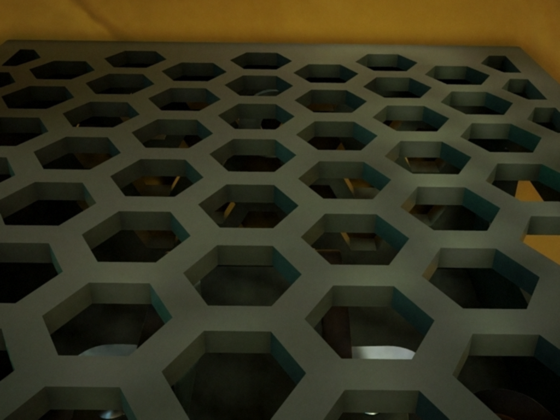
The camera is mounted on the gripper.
What's the z-distance of point (130,388) from the camera (centimeters)? Answer: 6.8 centimetres
Estimate the distance from the camera to point (228,138). (in centimeters) Answer: 12.2 centimetres
I want the depth gap: how far behind point (162,336) is point (0,365) (centimeters)? Answer: 8.5 centimetres
Estimate the real-world distance between point (130,388) and point (0,365). (in centimeters) Answer: 10.7 centimetres
Point (74,343) is how far from the camera (centimeters)? Answer: 17.2 centimetres
What distance separates point (350,88) from the camera (centimeters)? Answer: 14.5 centimetres
Estimate the true distance between point (376,66) and point (74,343). (in centimeters) Answer: 10.6 centimetres
